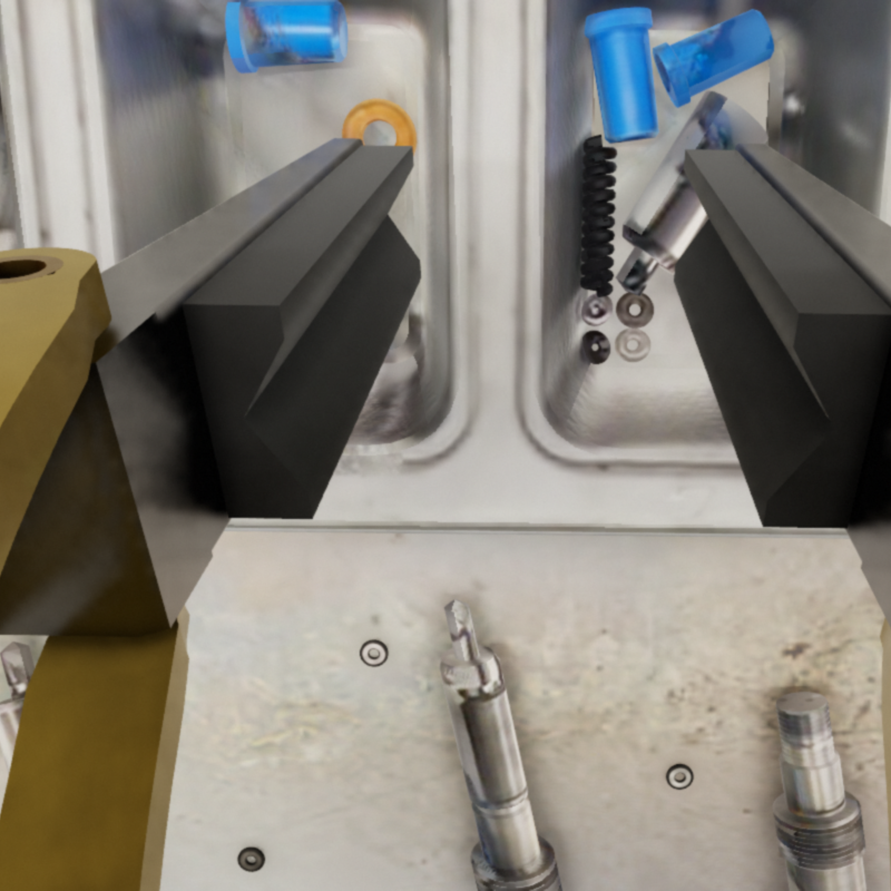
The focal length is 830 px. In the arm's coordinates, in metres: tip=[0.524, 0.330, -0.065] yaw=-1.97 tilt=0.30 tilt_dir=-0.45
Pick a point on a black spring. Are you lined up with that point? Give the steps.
Black spring: pixel (593, 225)
Spot straight below the gripper: (547, 222)
Gap right in the image ~ 0.009 m
Gap up in the image ~ 0.001 m
Image right, in the arm's axes = (cos(yaw), sin(yaw)) = (cos(-1.97), sin(-1.97)) = (-0.389, -0.921)
Image up, in the arm's axes = (-sin(yaw), cos(yaw)) = (0.921, -0.389)
Move = gap right * image right + gap up * image up = 0.009 * (-0.389, -0.921) + 0.001 * (0.921, -0.389) = (-0.003, -0.009) m
New position = tip + move = (0.524, 0.330) + (-0.003, -0.009) = (0.521, 0.321) m
Length of the move = sqrt((-0.003)**2 + (-0.009)**2) = 0.009 m
Lined up (within 0.02 m)? 0.009 < 0.02, so yes
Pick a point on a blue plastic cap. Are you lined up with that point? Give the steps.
Blue plastic cap: pixel (617, 87)
Spot straight below the gripper: (547, 222)
Gap right in the image ~ 0.013 m
Gap up in the image ~ 0.027 m
Image right, in the arm's axes = (cos(yaw), sin(yaw)) = (cos(-1.97), sin(-1.97)) = (-0.389, -0.921)
Image up, in the arm's axes = (-sin(yaw), cos(yaw)) = (0.921, -0.389)
Move = gap right * image right + gap up * image up = 0.013 * (-0.389, -0.921) + 0.027 * (0.921, -0.389) = (0.020, -0.022) m
New position = tip + move = (0.524, 0.330) + (0.020, -0.022) = (0.544, 0.308) m
Length of the move = sqrt(0.020**2 + (-0.022)**2) = 0.030 m
Lined up (within 0.02 m)? 0.030 >= 0.02, so no
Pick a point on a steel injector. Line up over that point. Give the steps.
Steel injector: pixel (463, 666)
Spot straight below the gripper: (547, 222)
Gap right in the image ~ -0.019 m
Gap up in the image ~ -0.102 m
Image right, in the arm's axes = (cos(yaw), sin(yaw)) = (cos(-1.97), sin(-1.97)) = (-0.389, -0.921)
Image up, in the arm's axes = (-sin(yaw), cos(yaw)) = (0.921, -0.389)
Move = gap right * image right + gap up * image up = -0.019 * (-0.389, -0.921) + (-0.102) * (0.921, -0.389) = (-0.087, 0.057) m
New position = tip + move = (0.524, 0.330) + (-0.087, 0.057) = (0.437, 0.387) m
Length of the move = sqrt((-0.087)**2 + 0.057**2) = 0.104 m
Lined up to begin with (within 0.02 m)? 0.104 >= 0.02, so no
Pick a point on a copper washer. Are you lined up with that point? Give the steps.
Copper washer: pixel (377, 105)
Spot straight below the gripper: (547, 222)
Gap right in the image ~ -0.037 m
Gap up in the image ~ 0.026 m
Image right, in the arm's axes = (cos(yaw), sin(yaw)) = (cos(-1.97), sin(-1.97)) = (-0.389, -0.921)
Image up, in the arm's axes = (-sin(yaw), cos(yaw)) = (0.921, -0.389)
Move = gap right * image right + gap up * image up = -0.037 * (-0.389, -0.921) + 0.026 * (0.921, -0.389) = (0.038, 0.024) m
New position = tip + move = (0.524, 0.330) + (0.038, 0.024) = (0.562, 0.354) m
Length of the move = sqrt(0.038**2 + 0.024**2) = 0.045 m
Lined up (within 0.02 m)? 0.045 >= 0.02, so no
